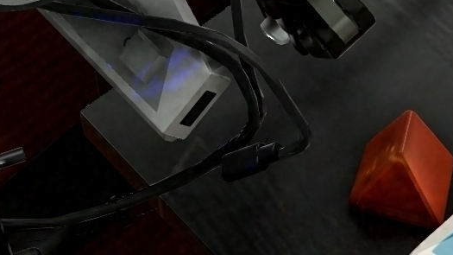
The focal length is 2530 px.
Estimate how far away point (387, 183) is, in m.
1.246
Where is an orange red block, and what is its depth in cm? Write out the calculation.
Location: (393, 175)
Edges: (394, 219), (419, 117)
Size in pixels = sqrt((419 - 394)^2 + (219 - 117)^2) = 105 px
Actual size: about 5.2 cm
Distance = focal length * actual size / size in pixels = 2530 * 5.2 / 105 = 125.3 cm
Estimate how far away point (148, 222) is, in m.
2.097
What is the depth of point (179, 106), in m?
1.071
